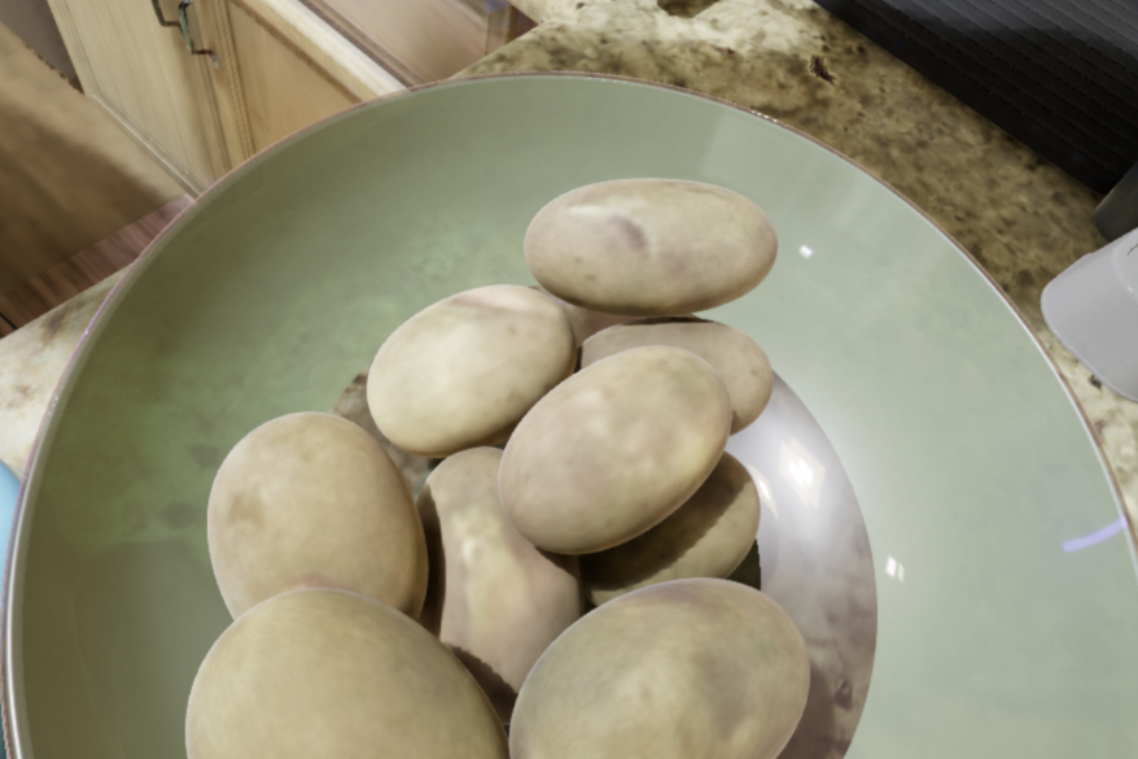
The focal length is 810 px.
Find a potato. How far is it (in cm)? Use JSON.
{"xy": [714, 249], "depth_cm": 27.8}
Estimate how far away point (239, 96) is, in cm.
94.6
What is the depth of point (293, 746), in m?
0.160
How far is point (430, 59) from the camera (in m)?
0.647
